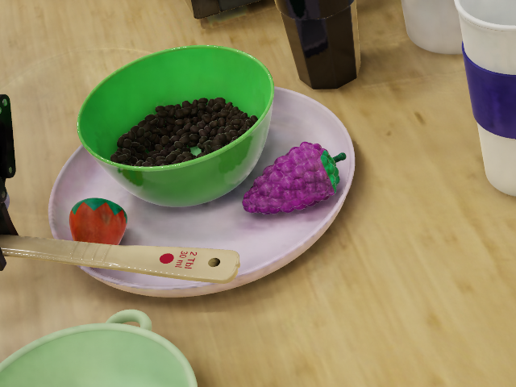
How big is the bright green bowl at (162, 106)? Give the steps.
Actual size ≈ 15.6 cm
Edges: (76, 126), (269, 126)
Size in pixels = 269 − 76 = 193 px
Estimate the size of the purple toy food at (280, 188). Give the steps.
Actual size ≈ 8.8 cm
Edges: (244, 208), (345, 154)
Size in pixels = √((345 − 244)² + (208 − 154)²) = 115 px
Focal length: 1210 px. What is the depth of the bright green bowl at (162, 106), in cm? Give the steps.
Distance = focal length × actual size ÷ size in pixels = 1210 × 15.6 ÷ 193 = 97.8 cm
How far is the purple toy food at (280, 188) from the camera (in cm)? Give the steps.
Distance = focal length × actual size ÷ size in pixels = 1210 × 8.8 ÷ 115 = 92.6 cm
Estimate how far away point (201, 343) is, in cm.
84.8
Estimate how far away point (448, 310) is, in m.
0.828
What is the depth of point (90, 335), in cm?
80.7
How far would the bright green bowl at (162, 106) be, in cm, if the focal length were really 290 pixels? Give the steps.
Distance = focal length × actual size ÷ size in pixels = 290 × 15.6 ÷ 193 = 23.4 cm
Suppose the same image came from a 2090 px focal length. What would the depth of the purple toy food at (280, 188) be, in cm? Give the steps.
Distance = focal length × actual size ÷ size in pixels = 2090 × 8.8 ÷ 115 = 159.9 cm
